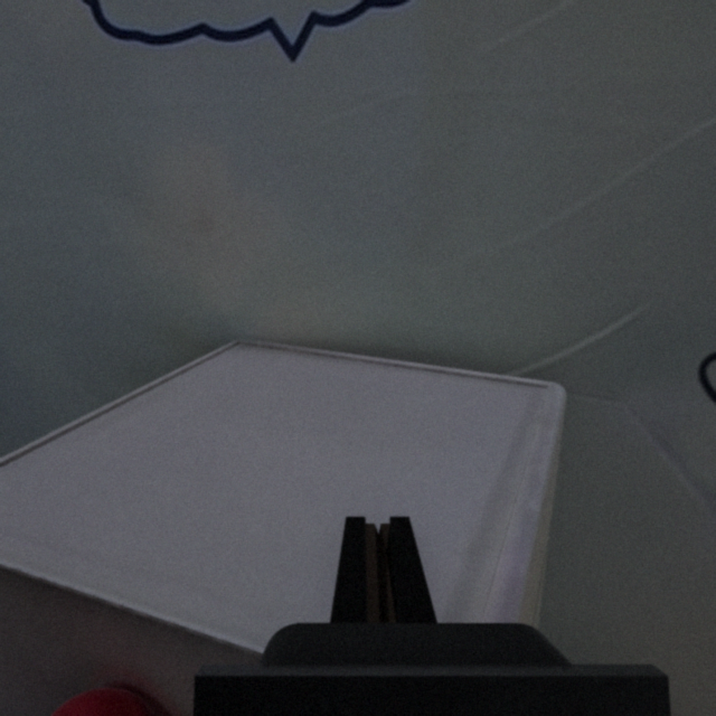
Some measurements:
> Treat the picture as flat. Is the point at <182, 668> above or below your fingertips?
In the picture, the point at <182, 668> is below the fingertips.
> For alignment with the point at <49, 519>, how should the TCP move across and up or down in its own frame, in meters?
The gripper should go 0.096 m left and 0.016 m down.
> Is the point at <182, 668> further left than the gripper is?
Yes
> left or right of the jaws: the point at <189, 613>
For the point at <189, 613>, it's left.
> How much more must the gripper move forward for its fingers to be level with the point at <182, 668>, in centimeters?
0.9 cm from the fingertips.
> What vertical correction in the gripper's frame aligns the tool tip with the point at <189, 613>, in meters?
Shift 0.017 m down.
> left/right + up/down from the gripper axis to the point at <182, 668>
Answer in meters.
Move 0.047 m left and 0.033 m down.
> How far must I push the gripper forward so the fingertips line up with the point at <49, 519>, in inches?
Still 1.9 in.
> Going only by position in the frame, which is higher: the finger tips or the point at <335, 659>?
In the frame, the finger tips appear higher than the point at <335, 659>.
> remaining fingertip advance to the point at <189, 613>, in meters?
Still 0.009 m.
